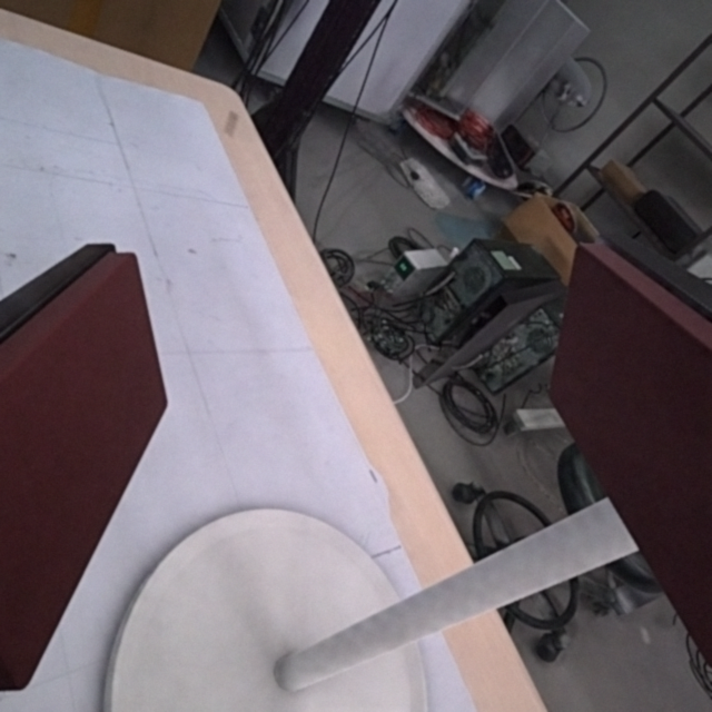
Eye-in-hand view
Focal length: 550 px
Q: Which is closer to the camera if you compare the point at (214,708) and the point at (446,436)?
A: the point at (214,708)
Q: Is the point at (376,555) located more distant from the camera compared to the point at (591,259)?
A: yes
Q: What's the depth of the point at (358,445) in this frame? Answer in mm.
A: 494 mm
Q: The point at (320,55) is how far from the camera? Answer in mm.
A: 1411 mm
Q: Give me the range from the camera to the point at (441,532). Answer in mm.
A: 515 mm
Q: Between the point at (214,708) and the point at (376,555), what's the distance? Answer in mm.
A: 167 mm
